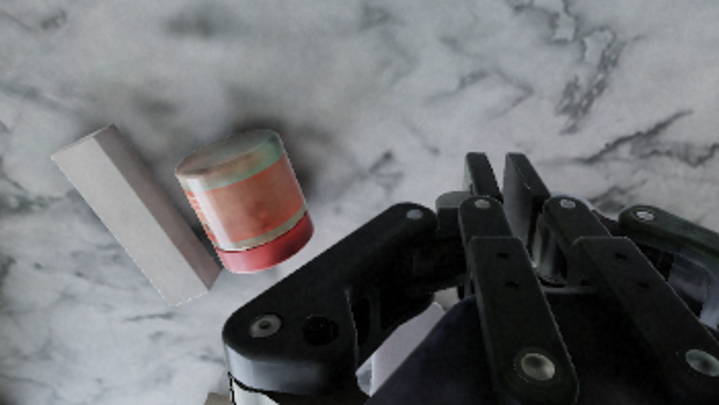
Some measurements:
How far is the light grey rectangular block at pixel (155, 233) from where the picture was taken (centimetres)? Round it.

25 centimetres

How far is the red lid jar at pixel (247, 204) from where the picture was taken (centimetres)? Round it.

20 centimetres

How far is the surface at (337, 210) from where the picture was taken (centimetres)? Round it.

25 centimetres

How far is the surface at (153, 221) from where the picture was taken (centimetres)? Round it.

24 centimetres

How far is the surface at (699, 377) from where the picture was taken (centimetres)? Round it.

7 centimetres

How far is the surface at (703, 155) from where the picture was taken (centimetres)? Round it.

22 centimetres

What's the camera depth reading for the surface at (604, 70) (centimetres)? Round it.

21 centimetres

